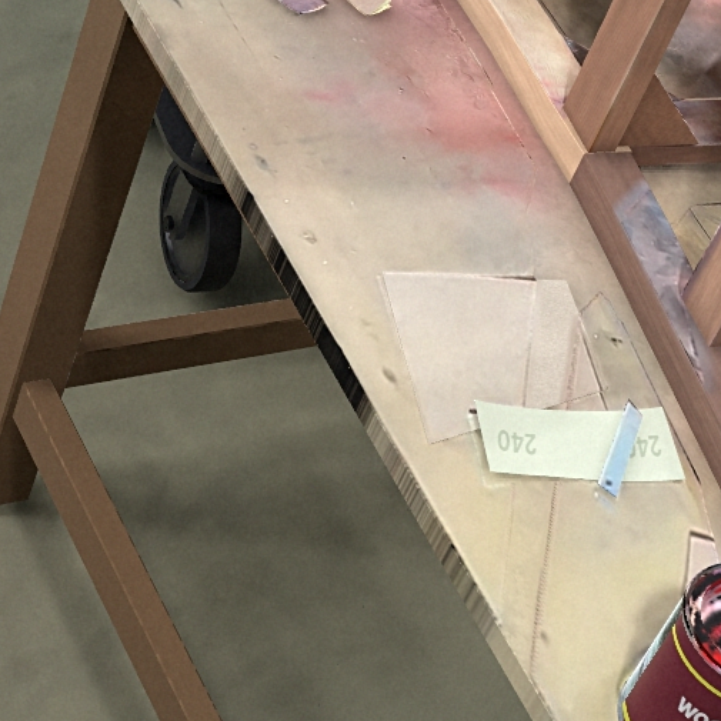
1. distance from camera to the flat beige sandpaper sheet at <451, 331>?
2.04 m
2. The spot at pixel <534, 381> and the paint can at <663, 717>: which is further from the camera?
The spot at pixel <534, 381>
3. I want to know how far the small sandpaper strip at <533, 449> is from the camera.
1.97 m
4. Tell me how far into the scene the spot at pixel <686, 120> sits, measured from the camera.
2.27 m
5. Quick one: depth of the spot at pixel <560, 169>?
2.23 m
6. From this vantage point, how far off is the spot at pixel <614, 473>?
1.98 m
